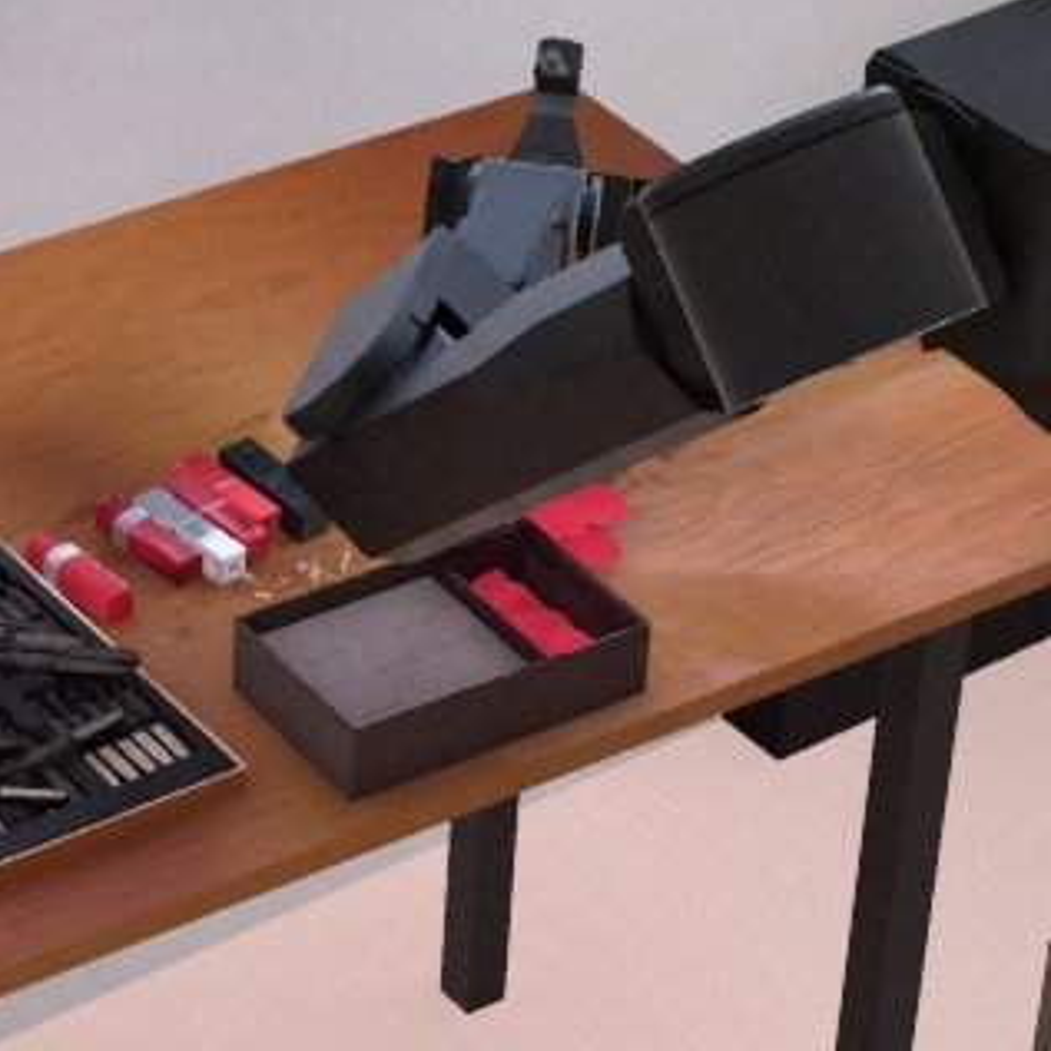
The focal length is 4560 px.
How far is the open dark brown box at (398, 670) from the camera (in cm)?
255.5
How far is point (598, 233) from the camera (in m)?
2.632
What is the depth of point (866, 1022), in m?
2.936
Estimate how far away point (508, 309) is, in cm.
215.5
